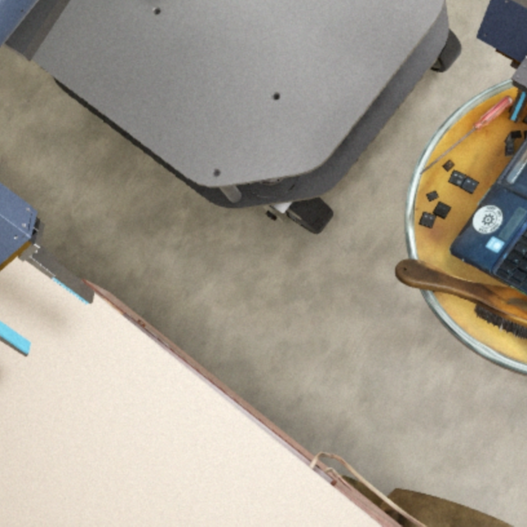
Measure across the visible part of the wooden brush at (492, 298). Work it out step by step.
Physical span ≈ 4.6 cm
Edges: (483, 319), (499, 285)
Apparent span = √((499 - 483)² + (319 - 285)²) = 38 px
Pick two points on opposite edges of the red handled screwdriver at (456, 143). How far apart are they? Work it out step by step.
Physical span ≈ 14.9 cm
Edges: (420, 174), (511, 98)
Apparent span = √((511 - 420)² + (174 - 98)²) = 119 px
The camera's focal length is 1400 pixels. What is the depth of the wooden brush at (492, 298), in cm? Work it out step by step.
Distance = focal length × physical span / apparent span = 1400 × 4.6 / 38 = 169.5 cm
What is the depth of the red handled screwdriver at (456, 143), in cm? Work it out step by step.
Distance = focal length × physical span / apparent span = 1400 × 14.9 / 119 = 175.3 cm
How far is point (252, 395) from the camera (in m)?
2.34
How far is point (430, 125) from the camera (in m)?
2.37
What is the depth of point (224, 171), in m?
2.00
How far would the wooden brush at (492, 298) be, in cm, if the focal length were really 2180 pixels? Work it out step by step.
Distance = focal length × physical span / apparent span = 2180 × 4.6 / 38 = 263.9 cm
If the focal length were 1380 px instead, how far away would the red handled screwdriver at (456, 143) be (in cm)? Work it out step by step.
Distance = focal length × physical span / apparent span = 1380 × 14.9 / 119 = 172.8 cm
